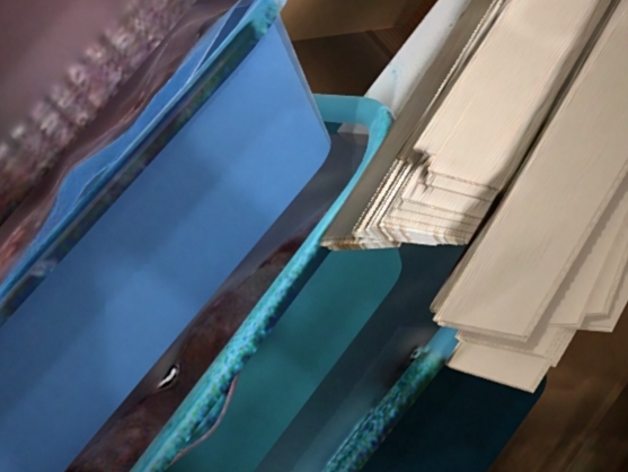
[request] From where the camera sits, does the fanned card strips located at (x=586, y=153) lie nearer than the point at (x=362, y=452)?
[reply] yes
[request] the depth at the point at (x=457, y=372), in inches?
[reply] 26.0 in
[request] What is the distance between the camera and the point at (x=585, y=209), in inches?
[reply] 16.3 in
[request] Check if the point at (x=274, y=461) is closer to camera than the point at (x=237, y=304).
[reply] no
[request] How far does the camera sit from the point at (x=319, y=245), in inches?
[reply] 22.5 in
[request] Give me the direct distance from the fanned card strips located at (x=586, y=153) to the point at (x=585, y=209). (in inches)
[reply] 1.1 in
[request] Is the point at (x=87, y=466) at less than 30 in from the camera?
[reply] yes
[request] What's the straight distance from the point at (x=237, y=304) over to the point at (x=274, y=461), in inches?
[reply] 5.2 in
